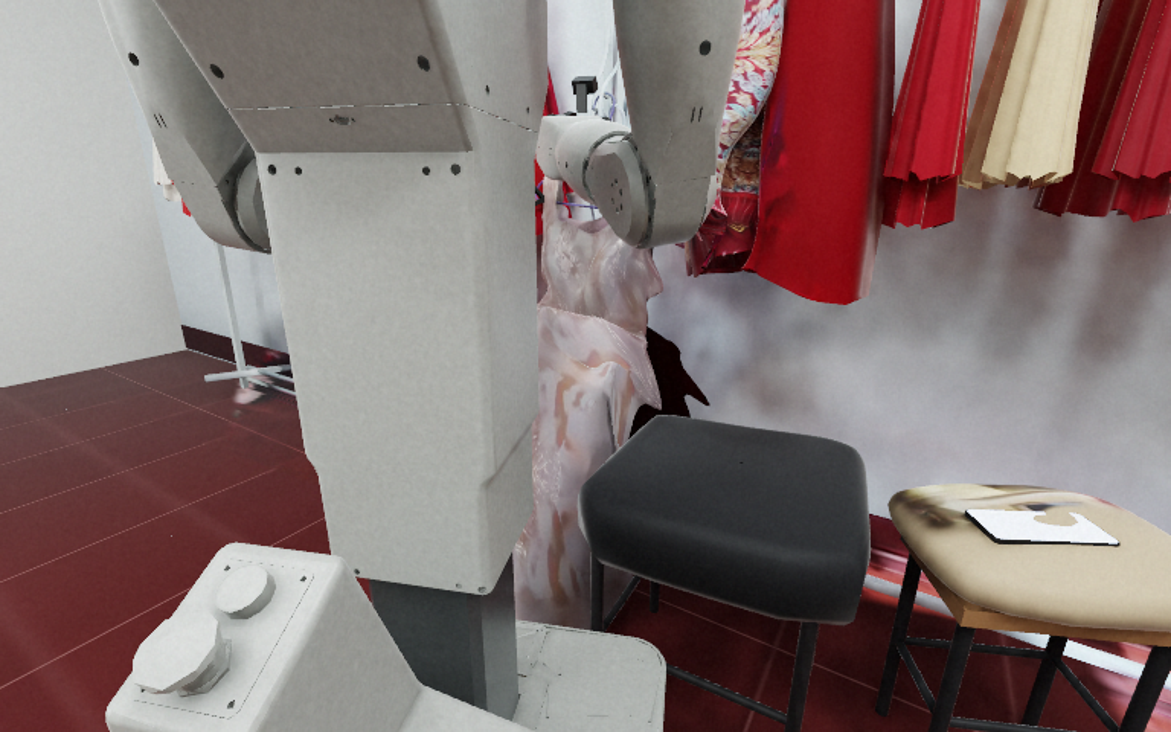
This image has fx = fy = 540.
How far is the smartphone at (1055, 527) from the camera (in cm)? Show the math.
Physical size ≈ 16.5 cm
Opposite edges: (977, 526), (1102, 529)
Size in the image = √((1102 - 977)² + (529 - 526)²) = 125 px
Depth = focal length · physical size / size in the image = 540 · 16.5 / 125 = 71.3 cm
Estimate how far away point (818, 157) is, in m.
0.822
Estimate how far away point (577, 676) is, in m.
0.746
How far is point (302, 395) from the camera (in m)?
0.475
